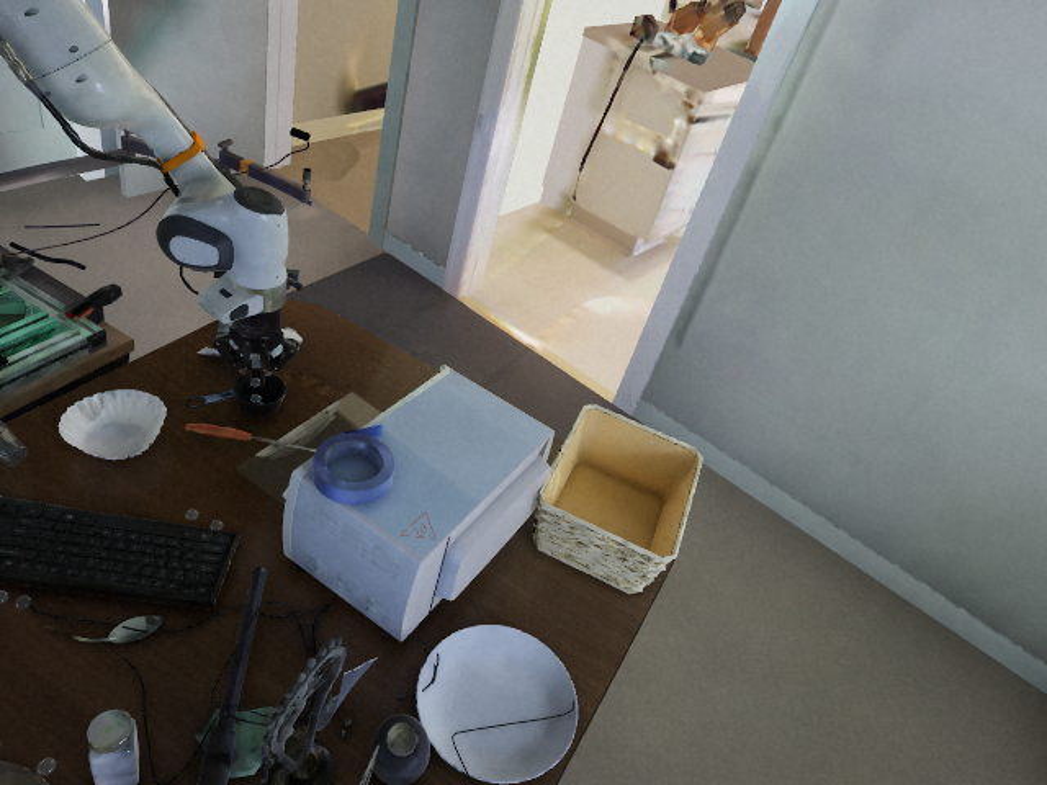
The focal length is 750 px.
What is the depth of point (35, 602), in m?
0.991
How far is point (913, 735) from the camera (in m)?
2.081
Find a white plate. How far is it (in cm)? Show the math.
Position in the image: (488, 699)
Edges: (417, 707), (577, 701)
Span in pixels = √((577 - 417)² + (707 - 701)²) = 160 px
Real span ≈ 22.1 cm
Depth = focal length × real span / span in pixels = 750 × 22.1 / 160 = 103.6 cm
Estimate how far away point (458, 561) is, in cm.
101.7
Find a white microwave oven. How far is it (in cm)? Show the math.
Position in the image: (445, 450)
Edges: (297, 571), (507, 402)
Span in pixels = √((507 - 297)² + (571 - 402)²) = 270 px
Real span ≈ 40.6 cm
Depth = focal length × real span / span in pixels = 750 × 40.6 / 270 = 112.8 cm
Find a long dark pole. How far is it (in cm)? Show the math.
Position in the image: (256, 583)
Edges: (230, 703), (260, 567)
Span in pixels = √((260 - 230)² + (703 - 567)²) = 139 px
Real span ≈ 18.6 cm
Depth = focal length × real span / span in pixels = 750 × 18.6 / 139 = 100.4 cm
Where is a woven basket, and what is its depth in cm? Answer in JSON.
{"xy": [596, 493], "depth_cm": 139.7}
